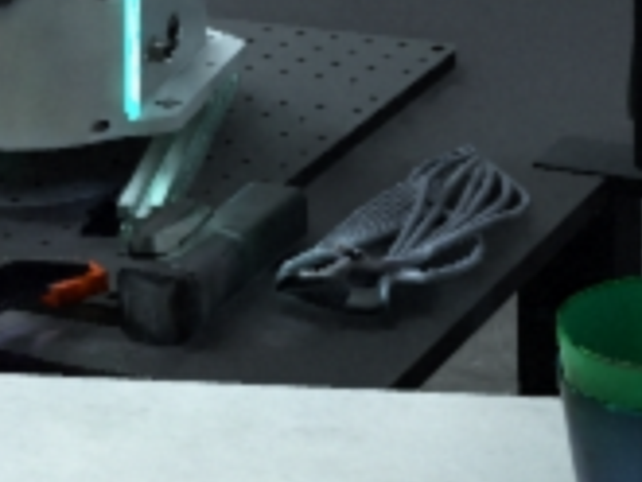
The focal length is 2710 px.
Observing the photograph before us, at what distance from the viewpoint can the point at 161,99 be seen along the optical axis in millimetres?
1596

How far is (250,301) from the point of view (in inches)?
58.49

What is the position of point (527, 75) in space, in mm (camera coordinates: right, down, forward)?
(136, -109, 1809)

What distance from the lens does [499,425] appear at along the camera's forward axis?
111.4cm

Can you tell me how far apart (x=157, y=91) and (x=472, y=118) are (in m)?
0.234

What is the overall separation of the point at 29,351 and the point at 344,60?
44.9cm

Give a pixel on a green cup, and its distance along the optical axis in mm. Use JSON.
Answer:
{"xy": [620, 355], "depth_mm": 1009}

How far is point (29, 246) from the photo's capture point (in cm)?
153.4

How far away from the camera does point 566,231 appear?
62.40 inches

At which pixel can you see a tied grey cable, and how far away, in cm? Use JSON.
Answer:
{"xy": [426, 184], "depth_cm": 158.4}

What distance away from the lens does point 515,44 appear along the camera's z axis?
1.868 metres

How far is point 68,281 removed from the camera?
4.774 feet

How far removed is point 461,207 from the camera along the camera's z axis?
156.7cm

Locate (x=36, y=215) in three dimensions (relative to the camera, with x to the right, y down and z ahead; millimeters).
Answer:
(-166, -15, 1577)
